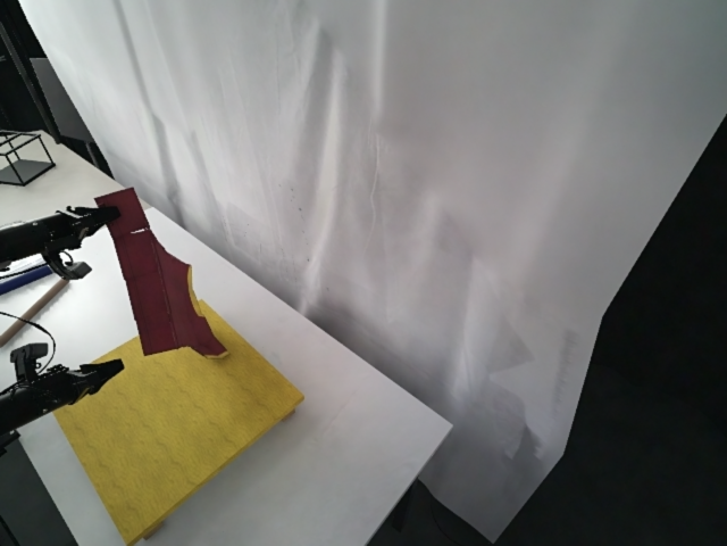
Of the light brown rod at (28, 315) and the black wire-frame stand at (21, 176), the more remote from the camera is the black wire-frame stand.
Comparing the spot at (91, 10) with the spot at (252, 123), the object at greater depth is the spot at (91, 10).
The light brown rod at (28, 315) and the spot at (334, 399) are 39.4 inches apart.
